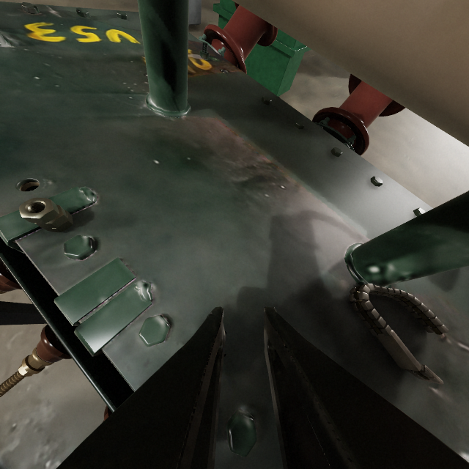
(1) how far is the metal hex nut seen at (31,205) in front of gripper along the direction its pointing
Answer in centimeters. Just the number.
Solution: 3.8
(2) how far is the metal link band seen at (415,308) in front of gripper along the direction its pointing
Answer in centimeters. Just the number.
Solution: 6.3
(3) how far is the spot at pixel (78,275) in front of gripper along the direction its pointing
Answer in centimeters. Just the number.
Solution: 3.0
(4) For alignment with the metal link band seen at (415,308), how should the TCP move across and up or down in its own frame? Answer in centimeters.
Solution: 16.4 to the right, then 4.7 down
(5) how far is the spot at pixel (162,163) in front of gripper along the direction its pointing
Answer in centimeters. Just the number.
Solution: 11.9
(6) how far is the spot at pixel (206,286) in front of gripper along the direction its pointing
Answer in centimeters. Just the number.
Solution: 4.3
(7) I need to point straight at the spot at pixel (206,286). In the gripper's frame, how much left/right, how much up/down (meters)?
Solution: 0.026 to the left, then 0.011 down
